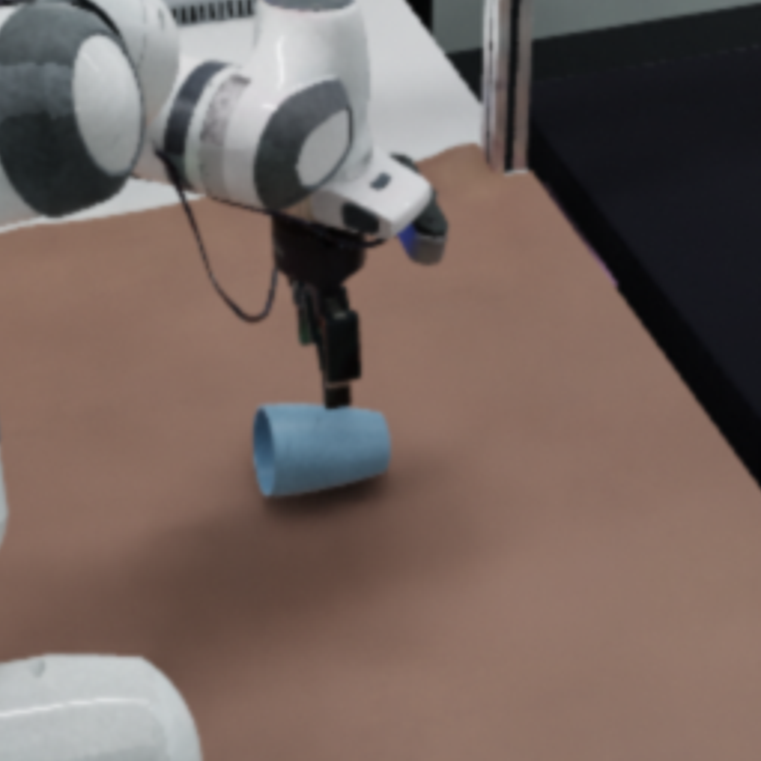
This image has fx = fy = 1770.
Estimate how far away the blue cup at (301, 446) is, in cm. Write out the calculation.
Real span ≈ 12.5 cm
Endpoints: (253, 452), (390, 437)
Span in pixels = √((390 - 253)² + (452 - 437)²) = 138 px
Distance from the camera = focal length · real span / span in pixels = 1770 · 12.5 / 138 = 160.3 cm
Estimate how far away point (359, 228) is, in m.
1.33
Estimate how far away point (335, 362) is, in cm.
138.2
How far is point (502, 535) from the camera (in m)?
1.49
